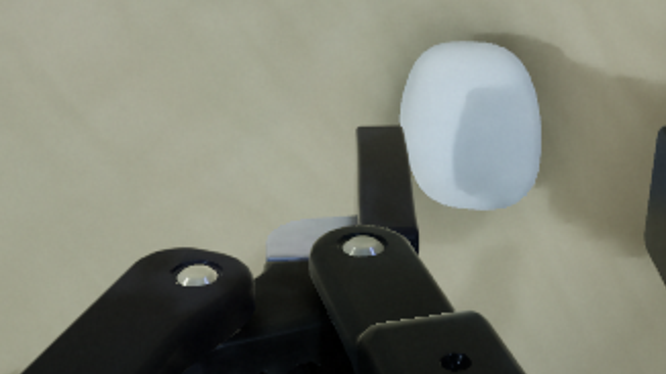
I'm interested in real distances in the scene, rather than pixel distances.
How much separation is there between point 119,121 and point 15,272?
0.04 meters

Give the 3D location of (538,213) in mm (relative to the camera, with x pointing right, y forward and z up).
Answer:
(44, 233, -6)

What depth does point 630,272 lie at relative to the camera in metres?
0.24

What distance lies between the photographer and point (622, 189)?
0.756 ft

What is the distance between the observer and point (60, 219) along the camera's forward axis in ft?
0.77

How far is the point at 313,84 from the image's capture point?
0.725 feet

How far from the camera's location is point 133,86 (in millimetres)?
222

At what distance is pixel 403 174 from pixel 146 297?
0.05 meters

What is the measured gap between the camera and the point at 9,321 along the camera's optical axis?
0.24 metres

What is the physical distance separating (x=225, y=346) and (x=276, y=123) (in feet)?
0.36

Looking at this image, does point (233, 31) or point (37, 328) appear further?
point (37, 328)

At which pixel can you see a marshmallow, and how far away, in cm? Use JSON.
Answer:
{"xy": [487, 105], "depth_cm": 19.6}

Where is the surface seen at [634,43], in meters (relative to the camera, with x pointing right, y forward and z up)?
(0.060, 0.217, 0.029)

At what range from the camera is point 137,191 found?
0.23 meters

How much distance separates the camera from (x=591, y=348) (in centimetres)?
24.7
